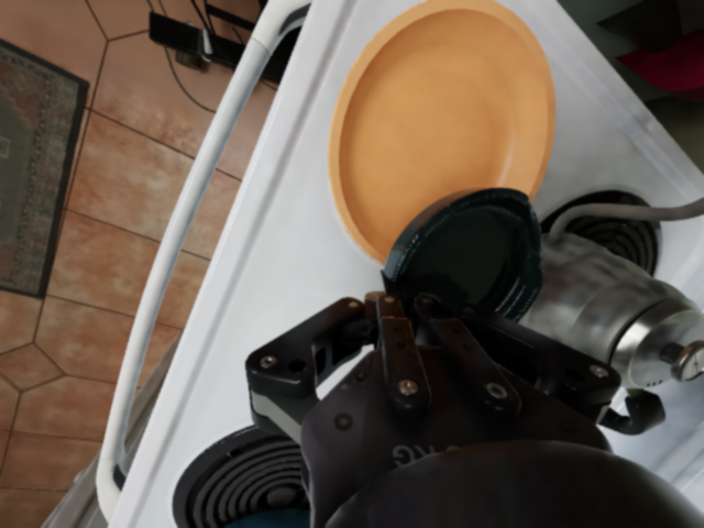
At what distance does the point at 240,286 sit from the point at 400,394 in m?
0.196

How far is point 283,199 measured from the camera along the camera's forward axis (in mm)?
213

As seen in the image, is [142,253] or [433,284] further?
[142,253]

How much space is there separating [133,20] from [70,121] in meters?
0.376

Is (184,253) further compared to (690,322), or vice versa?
(184,253)

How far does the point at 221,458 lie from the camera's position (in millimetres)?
288

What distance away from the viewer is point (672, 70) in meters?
0.440

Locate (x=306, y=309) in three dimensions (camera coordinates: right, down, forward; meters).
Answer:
(-0.044, 0.044, 0.250)

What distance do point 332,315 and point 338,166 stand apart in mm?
101

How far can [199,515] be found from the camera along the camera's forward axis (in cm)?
28.6

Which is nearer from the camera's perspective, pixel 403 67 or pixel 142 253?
pixel 403 67

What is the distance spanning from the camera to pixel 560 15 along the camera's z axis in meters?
0.206

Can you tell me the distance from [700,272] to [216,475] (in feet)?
2.178

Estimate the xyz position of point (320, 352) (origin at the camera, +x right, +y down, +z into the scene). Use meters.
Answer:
(-0.013, 0.037, 0.107)

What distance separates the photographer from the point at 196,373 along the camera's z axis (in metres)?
0.243

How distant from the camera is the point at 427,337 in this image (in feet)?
0.360

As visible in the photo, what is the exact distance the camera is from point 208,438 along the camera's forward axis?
274 mm

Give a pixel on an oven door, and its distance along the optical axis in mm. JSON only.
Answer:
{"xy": [197, 180], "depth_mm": 250}
